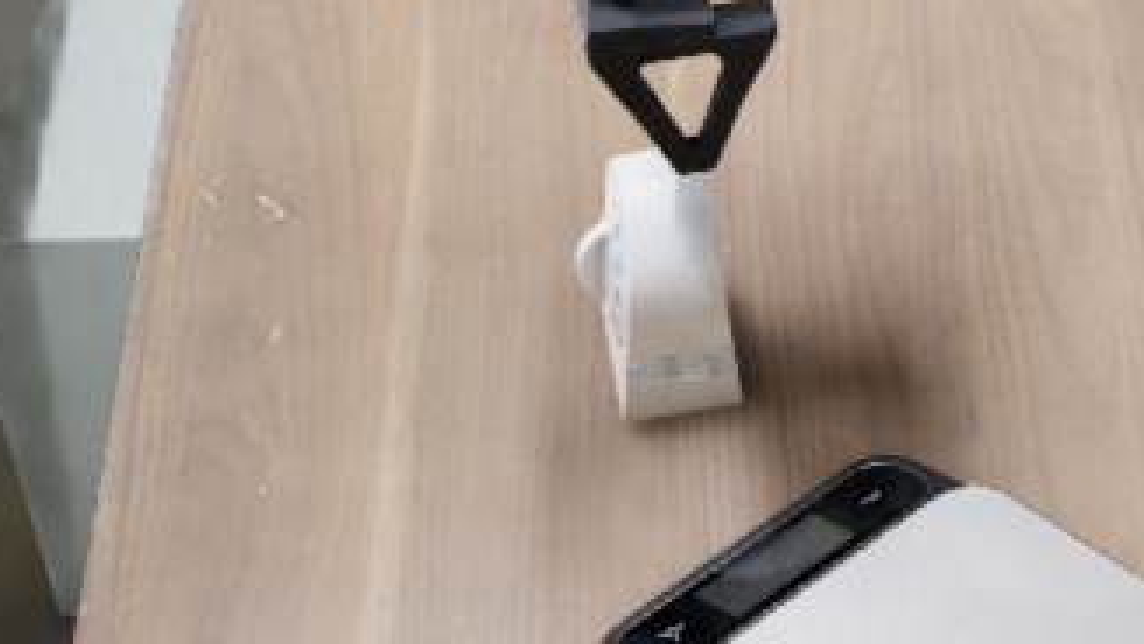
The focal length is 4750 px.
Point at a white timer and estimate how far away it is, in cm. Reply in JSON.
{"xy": [673, 232], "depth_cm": 175.2}
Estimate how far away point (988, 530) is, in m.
1.668
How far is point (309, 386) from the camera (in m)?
1.826
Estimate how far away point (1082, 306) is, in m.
1.810
